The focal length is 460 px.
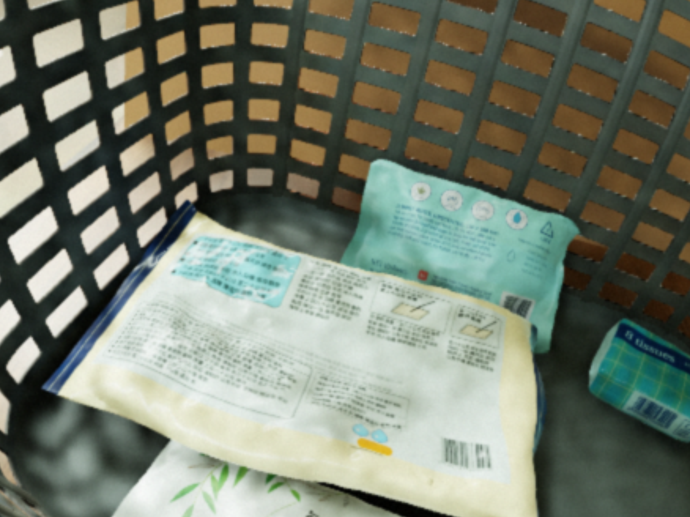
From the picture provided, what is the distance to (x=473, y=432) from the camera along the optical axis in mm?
175

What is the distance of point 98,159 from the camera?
183 millimetres

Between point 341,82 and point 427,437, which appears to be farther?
point 341,82

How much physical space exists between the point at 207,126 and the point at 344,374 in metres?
0.158

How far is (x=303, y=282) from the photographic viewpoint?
22.3 cm

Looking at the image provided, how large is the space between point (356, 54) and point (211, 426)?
0.635ft

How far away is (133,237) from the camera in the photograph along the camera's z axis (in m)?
0.223

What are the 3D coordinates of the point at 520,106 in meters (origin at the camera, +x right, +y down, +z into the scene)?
(0.137, -0.118, 0.330)

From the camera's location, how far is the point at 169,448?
0.552ft

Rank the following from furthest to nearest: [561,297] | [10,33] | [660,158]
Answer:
[561,297] → [660,158] → [10,33]

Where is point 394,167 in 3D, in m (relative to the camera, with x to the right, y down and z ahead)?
(0.028, -0.051, 0.256)

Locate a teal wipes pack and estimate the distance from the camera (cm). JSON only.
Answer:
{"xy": [460, 249], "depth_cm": 23.8}

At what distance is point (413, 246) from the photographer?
244mm

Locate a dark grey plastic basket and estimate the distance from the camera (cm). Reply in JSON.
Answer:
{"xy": [637, 502], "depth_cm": 18.0}

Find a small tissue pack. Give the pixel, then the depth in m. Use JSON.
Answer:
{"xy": [678, 404], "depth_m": 0.195}

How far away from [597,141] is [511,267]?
0.082m

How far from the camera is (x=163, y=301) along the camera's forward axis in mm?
194

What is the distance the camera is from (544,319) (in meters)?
0.239

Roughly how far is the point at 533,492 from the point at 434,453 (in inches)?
1.67

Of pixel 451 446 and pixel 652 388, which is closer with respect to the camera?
pixel 451 446
